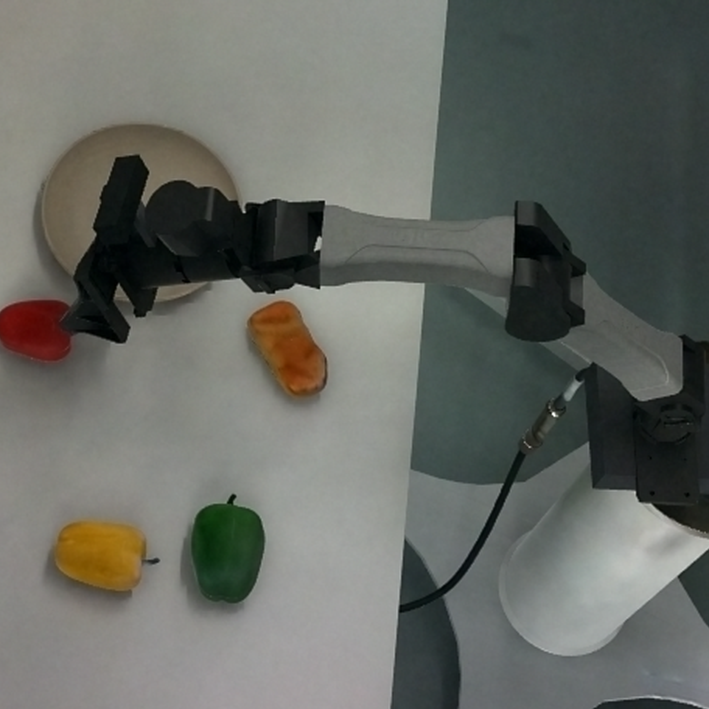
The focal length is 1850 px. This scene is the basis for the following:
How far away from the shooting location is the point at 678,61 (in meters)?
3.268

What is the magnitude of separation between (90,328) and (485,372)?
122.9cm

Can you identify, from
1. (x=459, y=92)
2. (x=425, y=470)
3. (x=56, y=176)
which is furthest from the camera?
(x=459, y=92)

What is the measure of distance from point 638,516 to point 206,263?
71.2 centimetres

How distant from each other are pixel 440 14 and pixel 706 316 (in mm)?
1035

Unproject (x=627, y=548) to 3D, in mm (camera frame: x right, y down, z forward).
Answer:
(334, 237, 2276)

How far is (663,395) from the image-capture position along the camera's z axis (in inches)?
76.30

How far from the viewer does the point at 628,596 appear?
2.420m

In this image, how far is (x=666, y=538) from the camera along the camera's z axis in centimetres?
220.7

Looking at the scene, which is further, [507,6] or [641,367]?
[507,6]

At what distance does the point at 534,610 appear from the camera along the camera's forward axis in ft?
8.545

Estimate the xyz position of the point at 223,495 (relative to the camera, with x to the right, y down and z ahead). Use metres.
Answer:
(-0.138, 0.148, 1.942)

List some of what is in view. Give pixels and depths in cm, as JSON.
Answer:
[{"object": "yellow pepper", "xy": [114, 548], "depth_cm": 183.3}, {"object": "red pepper", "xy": [20, 330], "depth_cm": 192.4}, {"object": "green pepper", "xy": [223, 534], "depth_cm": 185.7}, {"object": "orange brown bread loaf", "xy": [283, 319], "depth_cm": 199.0}]

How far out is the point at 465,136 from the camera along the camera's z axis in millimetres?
3133

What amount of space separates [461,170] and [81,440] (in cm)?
131.8

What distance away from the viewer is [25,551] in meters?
1.883

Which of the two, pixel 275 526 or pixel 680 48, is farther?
pixel 680 48

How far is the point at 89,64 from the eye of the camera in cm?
211.6
